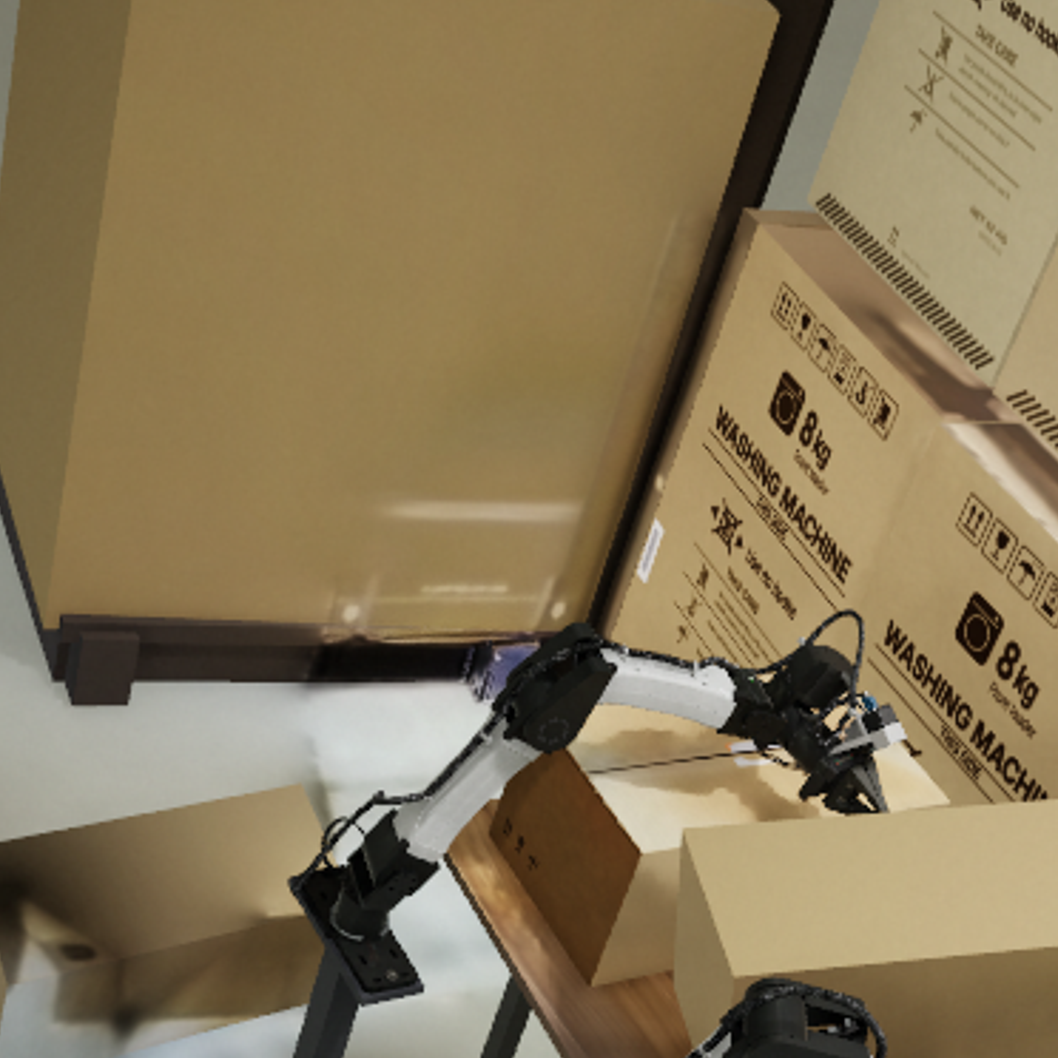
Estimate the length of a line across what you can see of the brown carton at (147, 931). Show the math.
True size ≈ 35.5 cm
Edge pixels: (118, 819), (176, 1040)
Size in pixels = sqrt((176 - 118)^2 + (1040 - 819)^2) = 228 px
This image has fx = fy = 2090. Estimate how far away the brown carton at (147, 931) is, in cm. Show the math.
Distance = focal length * true size / size in pixels = 2090 * 35.5 / 228 = 325.4 cm
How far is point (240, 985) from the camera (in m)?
3.252
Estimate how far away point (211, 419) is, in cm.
356.0
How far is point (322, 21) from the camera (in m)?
3.200
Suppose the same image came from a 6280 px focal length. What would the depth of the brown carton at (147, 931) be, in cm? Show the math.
Distance = focal length * true size / size in pixels = 6280 * 35.5 / 228 = 977.8 cm
